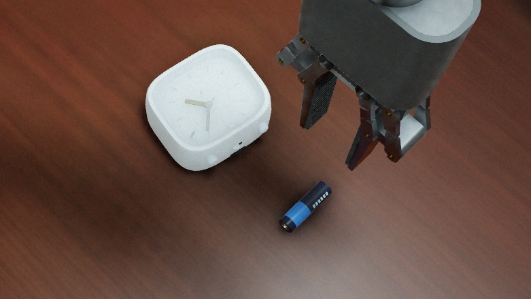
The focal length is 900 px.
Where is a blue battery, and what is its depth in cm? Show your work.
Position in the image: (289, 227)
Opposite edges: (282, 228), (327, 184)
Apparent size = sqrt((327 - 282)**2 + (228 - 184)**2) = 63 px
Physical size ~ 5.1 cm
Depth = focal length * physical size / apparent size = 900 * 5.1 / 63 = 72.9 cm
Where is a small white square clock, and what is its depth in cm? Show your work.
Position in the image: (187, 112)
Opposite edges: (160, 140), (257, 75)
Apparent size = sqrt((257 - 160)**2 + (140 - 75)**2) = 117 px
Physical size ~ 9.6 cm
Depth = focal length * physical size / apparent size = 900 * 9.6 / 117 = 73.8 cm
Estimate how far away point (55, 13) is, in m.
0.80
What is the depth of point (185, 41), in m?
0.79
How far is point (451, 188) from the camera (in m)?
0.74
